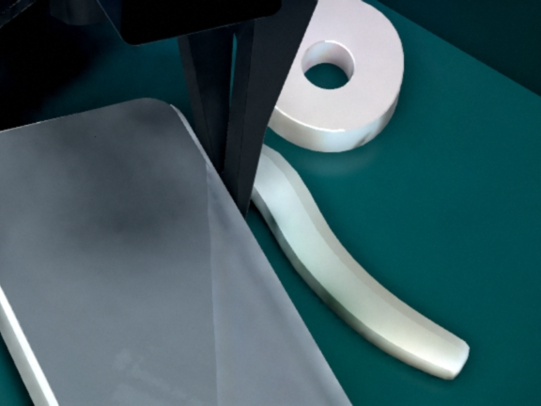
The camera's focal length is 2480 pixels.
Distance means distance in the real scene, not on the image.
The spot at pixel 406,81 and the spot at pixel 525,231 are 3in apart.
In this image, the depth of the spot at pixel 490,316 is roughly 28in.
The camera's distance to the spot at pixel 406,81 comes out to 31in.
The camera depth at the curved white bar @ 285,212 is 29in.
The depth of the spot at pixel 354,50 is 30in.
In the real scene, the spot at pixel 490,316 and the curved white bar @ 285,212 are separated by 3in, point to point.
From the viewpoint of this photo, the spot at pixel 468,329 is 28in away.
